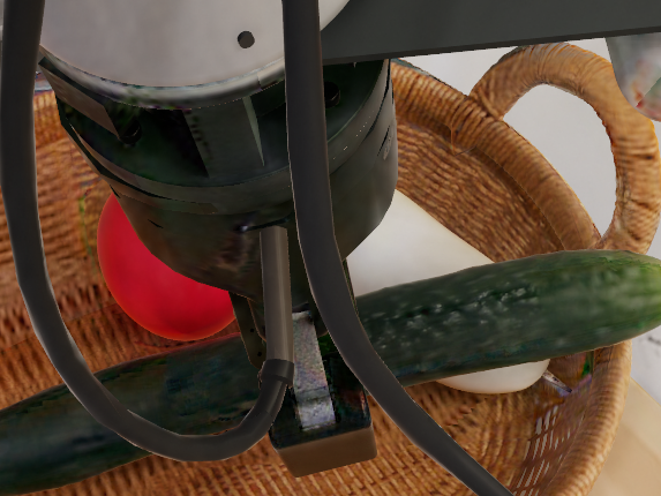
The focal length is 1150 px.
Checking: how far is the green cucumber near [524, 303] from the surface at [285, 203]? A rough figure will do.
7 inches.
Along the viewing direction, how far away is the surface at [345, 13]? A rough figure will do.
8 inches.
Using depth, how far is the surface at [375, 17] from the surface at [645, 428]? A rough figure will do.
14 inches.
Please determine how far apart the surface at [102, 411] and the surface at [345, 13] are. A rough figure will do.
3 inches.
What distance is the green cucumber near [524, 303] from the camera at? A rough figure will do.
17 inches.
